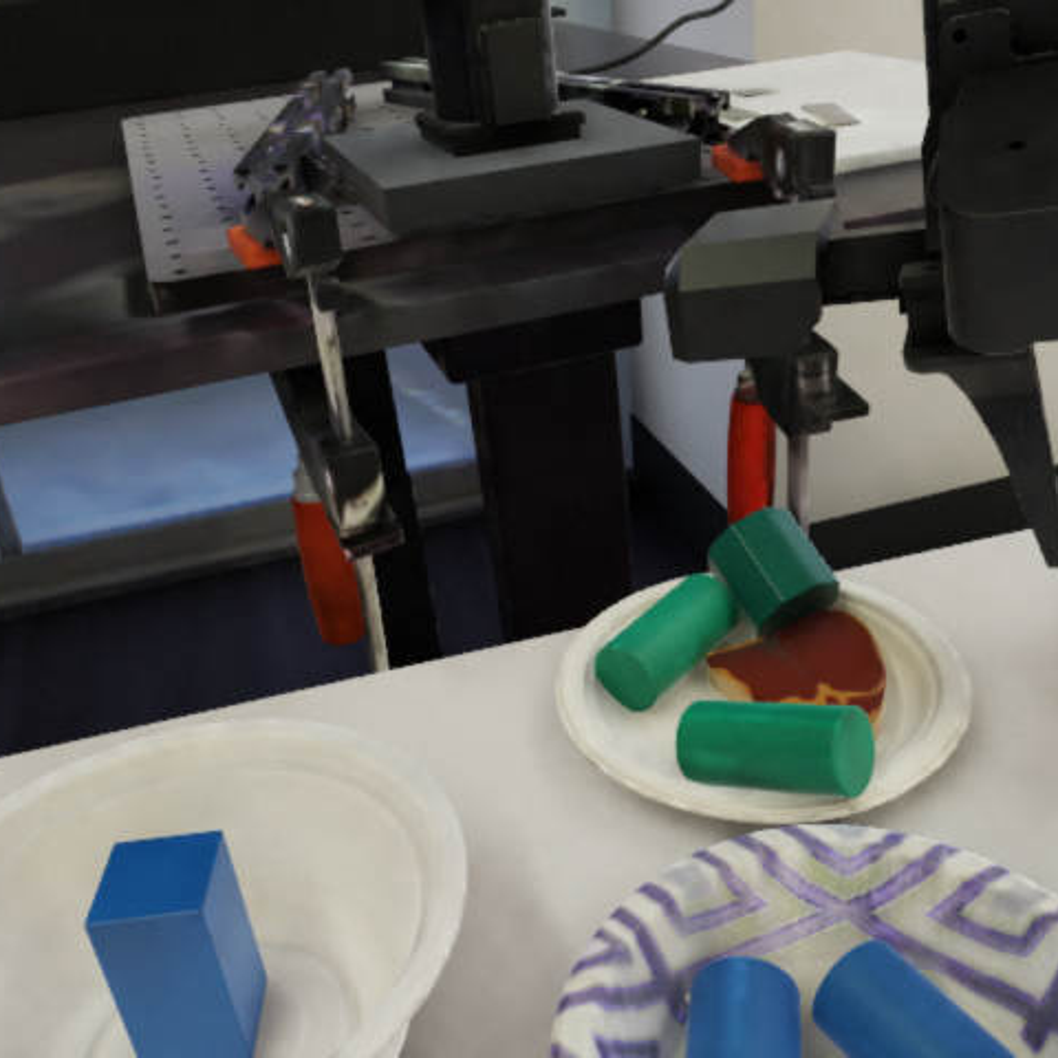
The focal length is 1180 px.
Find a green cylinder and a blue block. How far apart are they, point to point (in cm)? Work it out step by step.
Green cylinder: pixel (686, 613), depth: about 45.5 cm
Blue block: pixel (181, 944), depth: about 29.8 cm
Gap in the image plane: about 15.8 cm
Depth gap = 45.5 - 29.8 = 15.7 cm
Total distance = sqrt(gap in the image plane^2 + depth gap^2) = sqrt(15.8^2 + 15.7^2) = 22.3 cm
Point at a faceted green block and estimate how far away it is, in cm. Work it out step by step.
Pixel: (781, 589)
Edge pixels: (738, 520), (802, 618)
Apparent size = sqrt((802 - 738)^2 + (618 - 520)^2) = 117 px
Real size: about 4.6 cm
Depth = focal length * real size / apparent size = 1180 * 4.6 / 117 = 46.4 cm
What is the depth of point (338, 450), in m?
0.433
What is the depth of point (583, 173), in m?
0.496
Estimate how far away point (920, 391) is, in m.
1.786
